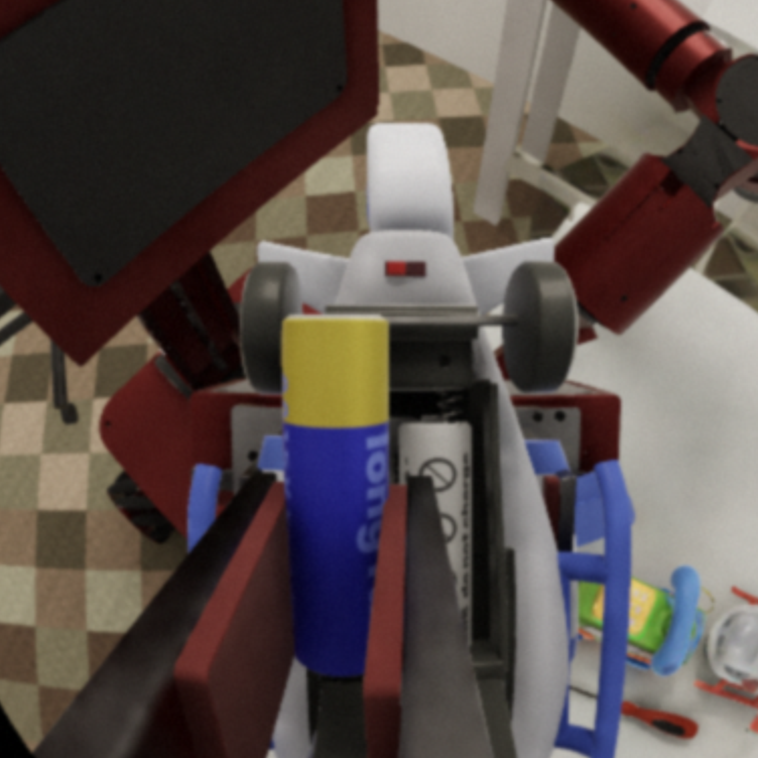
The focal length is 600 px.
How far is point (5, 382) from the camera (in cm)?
141.6
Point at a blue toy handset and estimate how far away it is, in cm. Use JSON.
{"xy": [678, 650], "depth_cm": 35.4}
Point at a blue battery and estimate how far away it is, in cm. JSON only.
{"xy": [331, 494], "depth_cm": 7.0}
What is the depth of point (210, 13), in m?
0.277
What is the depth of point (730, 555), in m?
0.466
